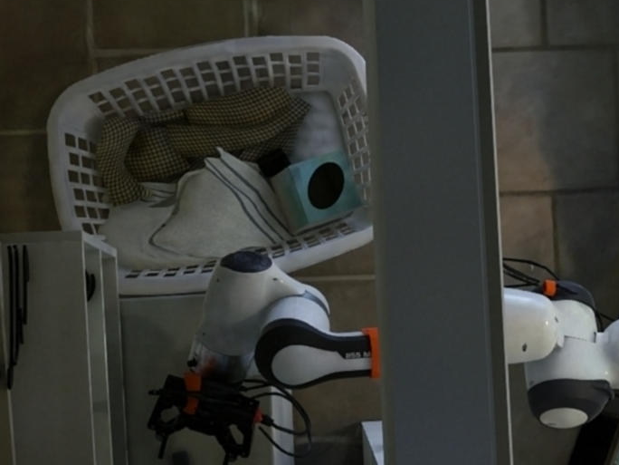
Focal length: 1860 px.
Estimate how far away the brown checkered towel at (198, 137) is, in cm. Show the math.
Real size ≈ 41.4 cm
Edge pixels: (99, 166), (312, 106)
Apparent size = √((312 − 99)² + (166 − 106)²) = 221 px
Depth = focal length × real size / apparent size = 1860 × 41.4 / 221 = 348.4 cm
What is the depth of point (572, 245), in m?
4.016
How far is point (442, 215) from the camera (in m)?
1.985
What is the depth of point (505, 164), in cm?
402.3
